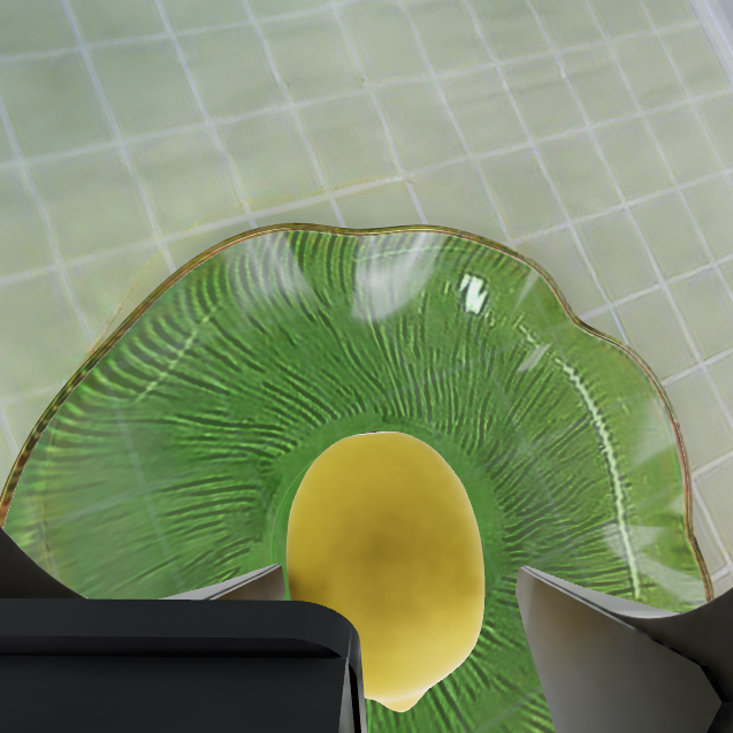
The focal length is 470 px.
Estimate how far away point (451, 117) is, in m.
0.225
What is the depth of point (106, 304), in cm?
17.9
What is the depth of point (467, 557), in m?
0.132
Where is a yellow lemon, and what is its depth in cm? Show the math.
Position in the image: (386, 517)
Edge pixels: (315, 459), (465, 659)
Size in the image = sqrt((465 - 315)^2 + (659 - 459)^2) = 250 px
Physical size: about 7.0 cm
Distance = focal length * physical size / size in the image = 470 * 7.0 / 250 = 13.2 cm
